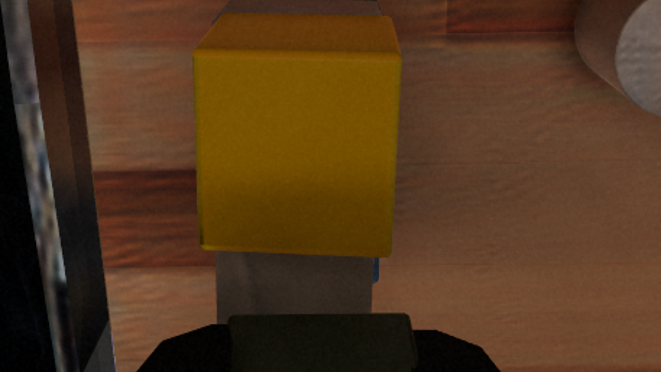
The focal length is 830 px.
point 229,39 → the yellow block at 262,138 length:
0.6 inches
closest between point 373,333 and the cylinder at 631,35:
point 373,333
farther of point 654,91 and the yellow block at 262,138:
point 654,91
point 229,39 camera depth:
4.5 inches
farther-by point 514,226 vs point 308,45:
4.0 inches
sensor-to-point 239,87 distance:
4.4 inches
